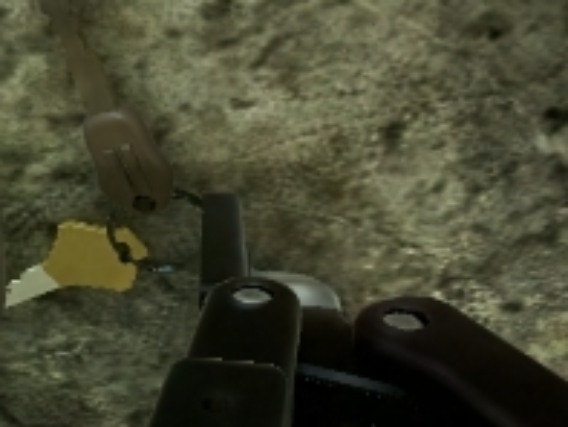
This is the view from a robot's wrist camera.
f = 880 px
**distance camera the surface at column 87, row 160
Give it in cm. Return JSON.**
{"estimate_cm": 19.8}

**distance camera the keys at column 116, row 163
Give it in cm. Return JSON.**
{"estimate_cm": 18.8}

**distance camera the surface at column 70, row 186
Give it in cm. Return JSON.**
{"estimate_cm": 20.3}

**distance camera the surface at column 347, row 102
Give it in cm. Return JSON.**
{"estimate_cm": 18.9}

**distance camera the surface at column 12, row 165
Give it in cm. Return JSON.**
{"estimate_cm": 19.8}

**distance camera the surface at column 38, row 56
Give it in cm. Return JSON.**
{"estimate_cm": 17.8}

